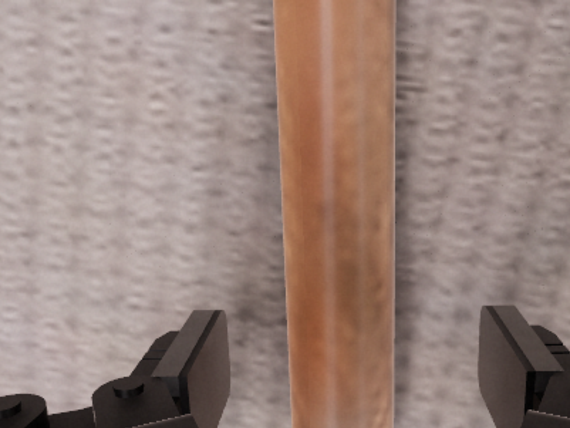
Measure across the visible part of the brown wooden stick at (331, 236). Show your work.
Real span ≈ 2.5 cm
Endpoints: (283, 236), (395, 236)
Apparent span = 395 - 283 = 112 px
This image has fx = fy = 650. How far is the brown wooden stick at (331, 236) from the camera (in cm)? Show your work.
Distance from the camera = focal length × real span / apparent span = 650 × 2.5 / 112 = 14.5 cm
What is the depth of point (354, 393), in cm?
15.0
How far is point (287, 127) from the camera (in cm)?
13.9
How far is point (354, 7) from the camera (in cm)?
12.7
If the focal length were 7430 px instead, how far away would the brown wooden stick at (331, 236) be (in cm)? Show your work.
Distance from the camera = focal length × real span / apparent span = 7430 × 2.5 / 112 = 165.8 cm
